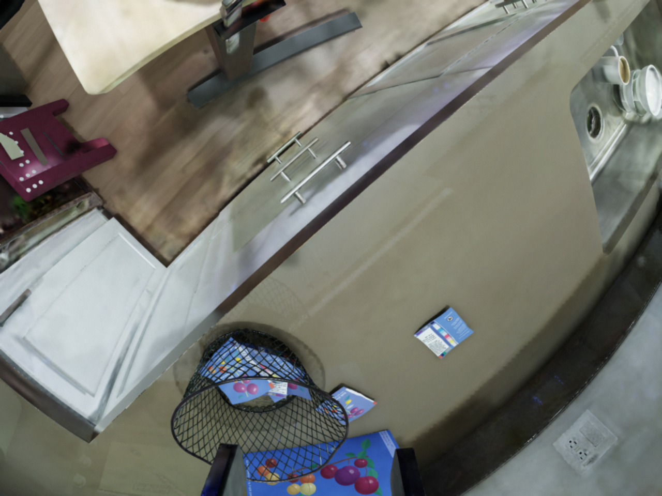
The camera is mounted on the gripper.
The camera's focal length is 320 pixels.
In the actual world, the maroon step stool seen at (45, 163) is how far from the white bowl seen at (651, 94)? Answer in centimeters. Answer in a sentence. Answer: The distance separating the maroon step stool seen at (45, 163) and the white bowl seen at (651, 94) is roughly 183.3 centimetres.
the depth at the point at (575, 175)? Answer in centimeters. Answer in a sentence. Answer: In camera coordinates, the point at (575, 175) has a depth of 41.6 centimetres.
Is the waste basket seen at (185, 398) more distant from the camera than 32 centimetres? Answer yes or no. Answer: no
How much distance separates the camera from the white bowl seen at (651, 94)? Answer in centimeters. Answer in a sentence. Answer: The estimated depth of the white bowl seen at (651, 94) from the camera is 55.1 centimetres.
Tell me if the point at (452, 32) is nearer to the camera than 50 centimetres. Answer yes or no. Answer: no
